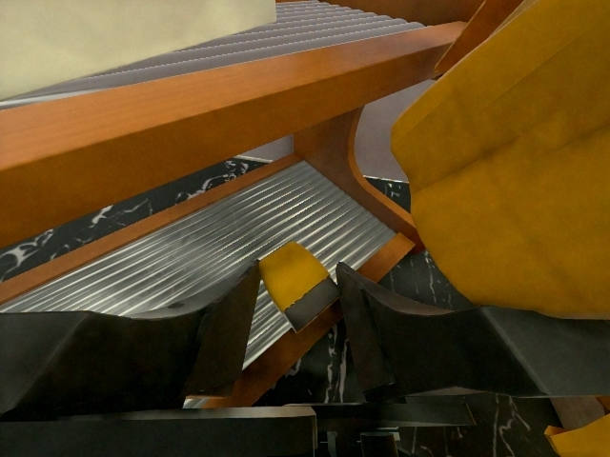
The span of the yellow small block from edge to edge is 54 millimeters.
